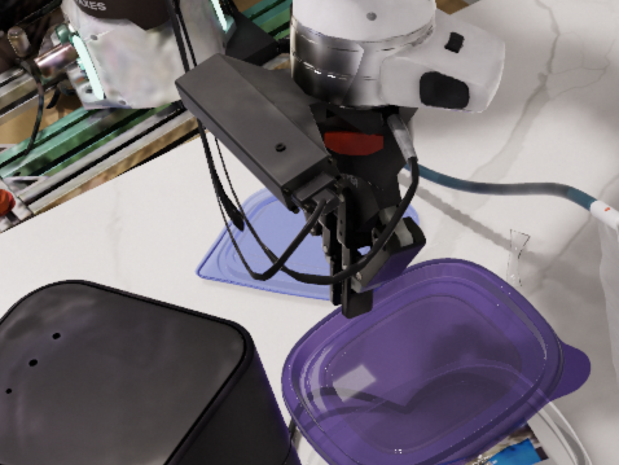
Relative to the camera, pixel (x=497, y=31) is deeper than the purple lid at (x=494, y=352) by 1.3 ft.
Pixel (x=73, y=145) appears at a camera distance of 6.1 ft.
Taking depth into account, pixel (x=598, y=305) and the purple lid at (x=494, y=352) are 0.5 ft apart.
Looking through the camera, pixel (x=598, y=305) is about 4.2 ft away.
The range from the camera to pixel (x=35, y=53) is 6.5 ft.
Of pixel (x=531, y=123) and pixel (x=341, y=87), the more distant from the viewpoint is pixel (x=531, y=123).
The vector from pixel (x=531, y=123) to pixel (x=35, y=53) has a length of 2.4 ft.
